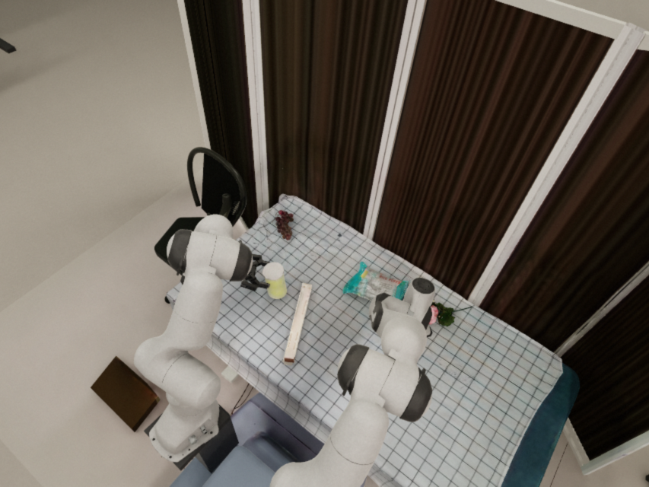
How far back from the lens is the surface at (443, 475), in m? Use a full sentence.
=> The surface at (443, 475) sits 1.44 m from the camera.
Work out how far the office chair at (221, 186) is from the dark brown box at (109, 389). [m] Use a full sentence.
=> A straight line from the office chair at (221, 186) to the dark brown box at (109, 389) would be 1.08 m long.
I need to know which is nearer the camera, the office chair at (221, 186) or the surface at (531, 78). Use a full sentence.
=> Of the office chair at (221, 186) and the surface at (531, 78), nearest the camera position is the surface at (531, 78).
